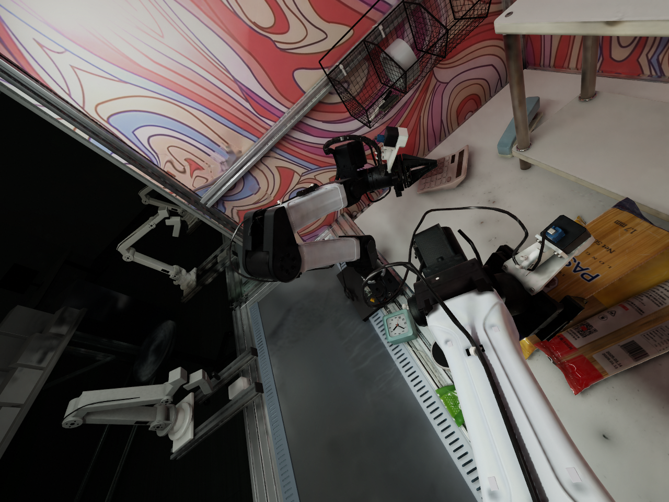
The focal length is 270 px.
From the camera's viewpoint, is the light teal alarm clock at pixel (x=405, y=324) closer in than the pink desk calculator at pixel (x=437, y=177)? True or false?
true
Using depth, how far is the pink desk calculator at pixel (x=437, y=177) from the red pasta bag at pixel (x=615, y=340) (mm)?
525 mm
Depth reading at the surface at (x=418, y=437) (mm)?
511 mm
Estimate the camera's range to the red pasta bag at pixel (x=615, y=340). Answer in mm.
406 mm
